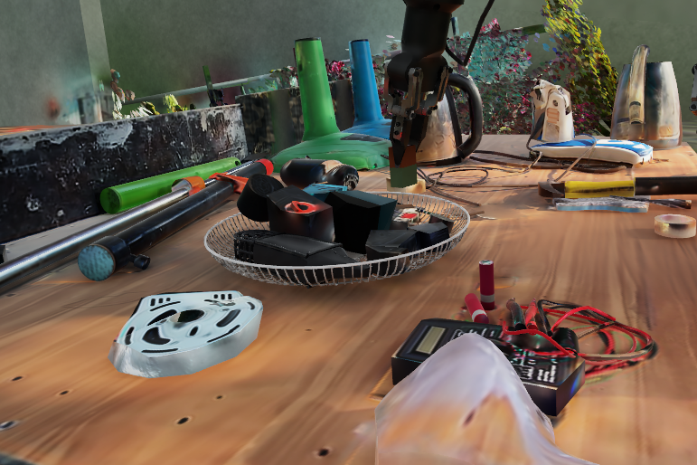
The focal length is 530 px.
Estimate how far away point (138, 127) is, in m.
1.16
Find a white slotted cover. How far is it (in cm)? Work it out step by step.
Position in the image: (155, 347)
Edge pixels: (115, 337), (258, 331)
Size in the image = √((258 - 115)² + (337 - 331)²) = 143 px
Real size ≈ 13.1 cm
Distance from the camera = focal length · real size / size in the image = 530 · 13.1 / 143 = 48.6 cm
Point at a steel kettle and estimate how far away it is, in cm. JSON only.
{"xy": [633, 116], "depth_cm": 135.9}
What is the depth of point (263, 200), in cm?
72.8
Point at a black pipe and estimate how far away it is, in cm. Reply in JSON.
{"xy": [103, 260], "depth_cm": 67.8}
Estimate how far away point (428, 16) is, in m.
0.54
